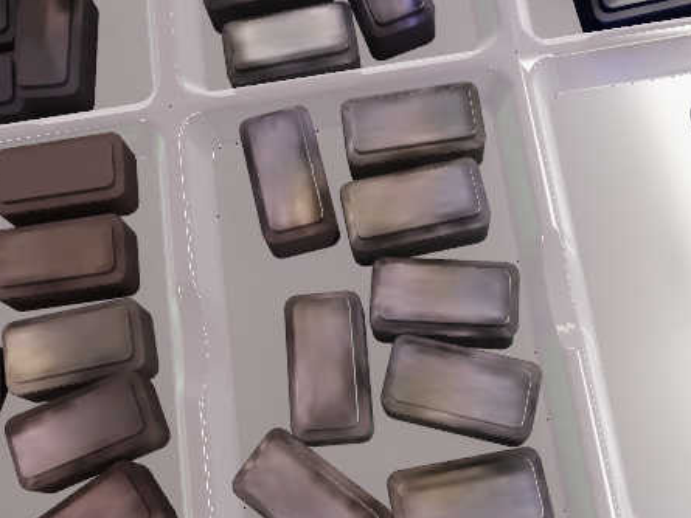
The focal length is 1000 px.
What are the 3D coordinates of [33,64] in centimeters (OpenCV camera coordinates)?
(-6.4, -4.0, 20.4)

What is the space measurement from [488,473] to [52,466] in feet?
0.26

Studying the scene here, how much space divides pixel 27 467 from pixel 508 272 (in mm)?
94

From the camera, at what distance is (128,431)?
0.594ft

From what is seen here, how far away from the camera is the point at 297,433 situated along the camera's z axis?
18.1 cm

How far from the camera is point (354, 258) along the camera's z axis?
197mm

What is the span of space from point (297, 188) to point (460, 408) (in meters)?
0.05

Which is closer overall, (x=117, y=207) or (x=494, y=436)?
(x=494, y=436)

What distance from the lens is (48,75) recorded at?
0.665 ft

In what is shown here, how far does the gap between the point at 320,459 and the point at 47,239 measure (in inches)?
2.67

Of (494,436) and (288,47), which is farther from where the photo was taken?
(288,47)

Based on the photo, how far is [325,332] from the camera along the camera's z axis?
0.601 ft

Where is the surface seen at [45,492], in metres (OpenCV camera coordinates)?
(-0.056, 0.044, 0.189)

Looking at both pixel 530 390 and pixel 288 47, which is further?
pixel 288 47

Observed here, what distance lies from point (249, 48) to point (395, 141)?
0.118 feet

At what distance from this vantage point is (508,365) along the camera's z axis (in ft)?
0.59

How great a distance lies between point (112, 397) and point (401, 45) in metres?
0.09

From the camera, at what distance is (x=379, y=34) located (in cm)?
20.1

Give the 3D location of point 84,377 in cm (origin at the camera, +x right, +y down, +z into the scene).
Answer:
(-4.9, 2.2, 18.7)

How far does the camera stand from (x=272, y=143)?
194mm

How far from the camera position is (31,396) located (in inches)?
7.48
